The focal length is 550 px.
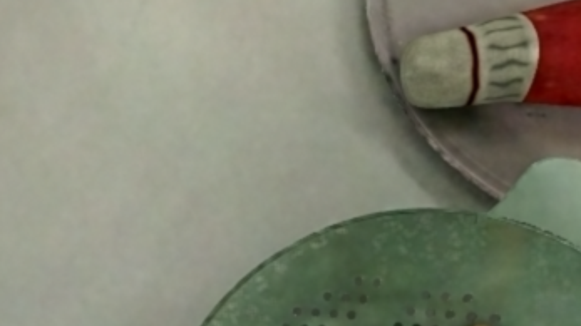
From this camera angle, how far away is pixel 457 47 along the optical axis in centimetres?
25.0

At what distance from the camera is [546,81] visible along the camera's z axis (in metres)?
0.24

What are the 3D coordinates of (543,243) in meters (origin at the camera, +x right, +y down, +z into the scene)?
(0.081, 0.026, 0.178)

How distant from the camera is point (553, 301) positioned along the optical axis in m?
0.21

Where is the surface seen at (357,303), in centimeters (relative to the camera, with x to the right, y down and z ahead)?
(3.0, 6.5, 25.4)

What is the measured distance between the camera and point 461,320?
9.77 inches

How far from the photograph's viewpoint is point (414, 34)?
297 millimetres

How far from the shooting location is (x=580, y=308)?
0.20 meters

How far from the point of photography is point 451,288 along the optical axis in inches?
9.40

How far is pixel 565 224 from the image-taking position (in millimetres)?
172

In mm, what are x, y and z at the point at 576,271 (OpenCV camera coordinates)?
(94, 36, 183)

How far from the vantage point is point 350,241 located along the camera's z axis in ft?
0.68
